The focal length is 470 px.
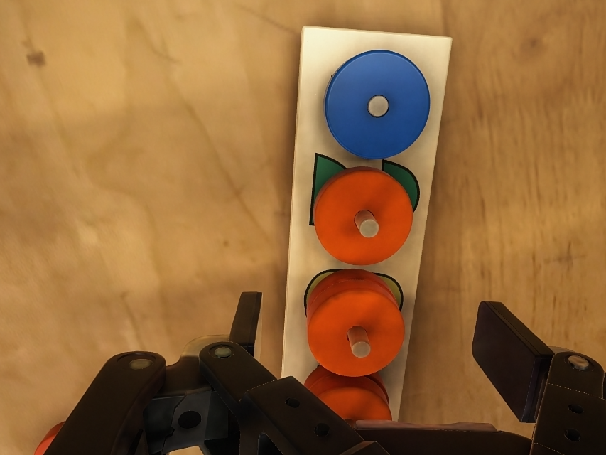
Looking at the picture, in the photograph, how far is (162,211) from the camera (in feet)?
0.626

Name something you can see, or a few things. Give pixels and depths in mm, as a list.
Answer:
- blue ring (407, 85): 158 mm
- orange ring (336, 301): 169 mm

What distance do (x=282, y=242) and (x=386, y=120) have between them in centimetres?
6.7

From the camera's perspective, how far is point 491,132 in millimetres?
186

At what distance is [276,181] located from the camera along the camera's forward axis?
0.189 metres

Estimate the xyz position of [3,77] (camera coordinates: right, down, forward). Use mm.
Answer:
(-111, -56, 174)

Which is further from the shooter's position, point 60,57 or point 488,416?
point 488,416

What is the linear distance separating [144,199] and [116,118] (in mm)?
33

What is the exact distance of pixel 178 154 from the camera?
0.185 m

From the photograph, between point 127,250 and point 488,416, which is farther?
point 488,416

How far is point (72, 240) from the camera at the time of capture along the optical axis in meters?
0.193

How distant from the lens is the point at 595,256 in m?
0.203

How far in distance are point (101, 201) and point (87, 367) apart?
0.077 metres

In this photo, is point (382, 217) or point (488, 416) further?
point (488, 416)

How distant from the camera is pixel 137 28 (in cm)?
17.1

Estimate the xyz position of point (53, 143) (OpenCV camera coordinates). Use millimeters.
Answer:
(-96, -32, 182)

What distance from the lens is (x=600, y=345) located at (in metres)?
0.216

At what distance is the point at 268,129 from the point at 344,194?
0.137 ft
